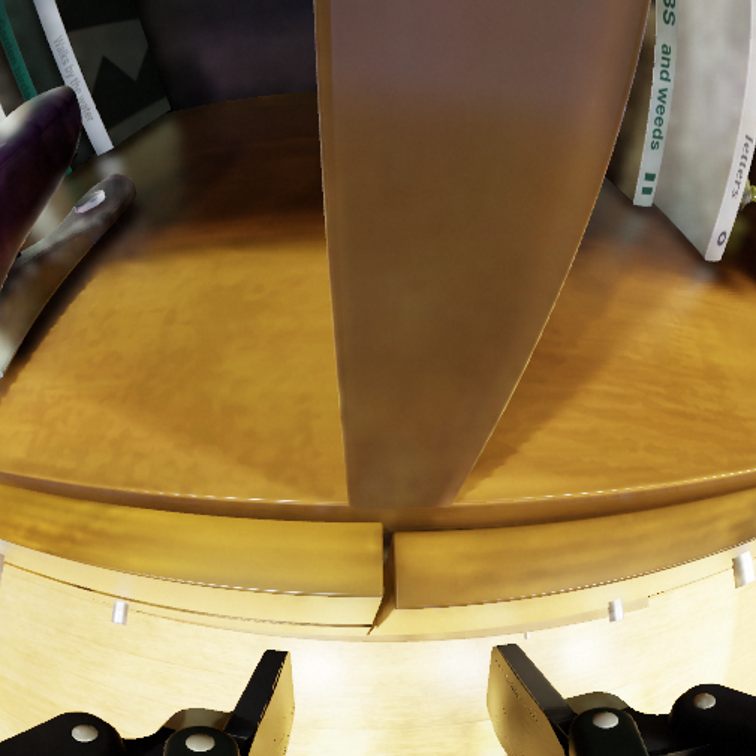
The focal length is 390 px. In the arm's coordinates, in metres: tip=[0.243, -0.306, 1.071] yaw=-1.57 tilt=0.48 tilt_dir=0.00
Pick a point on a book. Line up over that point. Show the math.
Book: pixel (126, 98)
Where the gripper would land: (366, 644)
Offset right in the picture ≈ -0.197 m
Offset up in the picture ≈ 0.324 m
Picture right, in the arm's axes = (cos(yaw), sin(yaw)) = (cos(-1.57), sin(-1.57)) = (0.001, -1.000)
Picture up, in the arm's axes = (-sin(yaw), cos(yaw)) = (1.000, 0.001)
Move = offset right * picture right + offset up * picture up = -0.197 * (0.001, -1.000) + 0.324 * (1.000, 0.001) = (0.324, 0.197) m
Target = tip + move = (0.243, -0.306) + (0.324, 0.197) = (0.567, -0.109) m
Length of the move = sqrt(0.324^2 + 0.197^2) = 0.379 m
Lined up already (within 0.02 m)? 0.379 >= 0.02, so no
